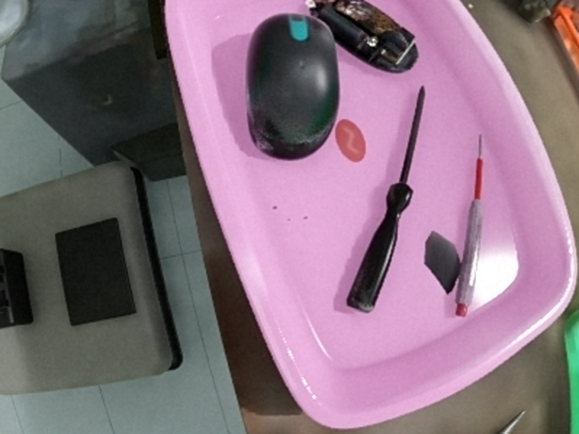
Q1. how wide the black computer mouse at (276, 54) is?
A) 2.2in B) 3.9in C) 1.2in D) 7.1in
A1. A)

